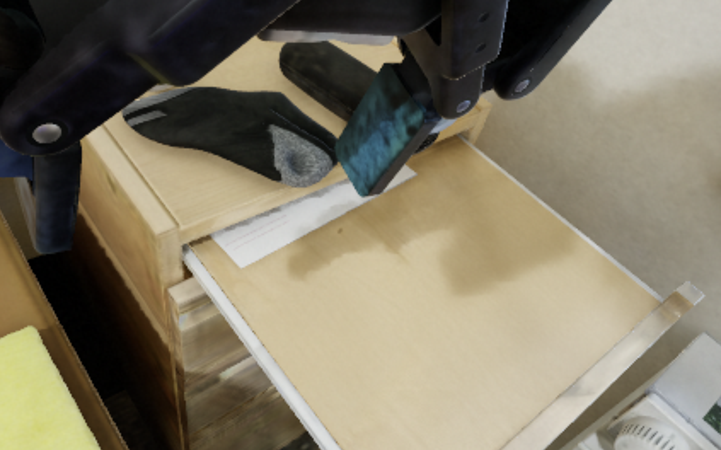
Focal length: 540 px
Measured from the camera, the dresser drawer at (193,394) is 566mm away.
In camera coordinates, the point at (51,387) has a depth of 316mm.
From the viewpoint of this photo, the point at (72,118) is 82mm away.
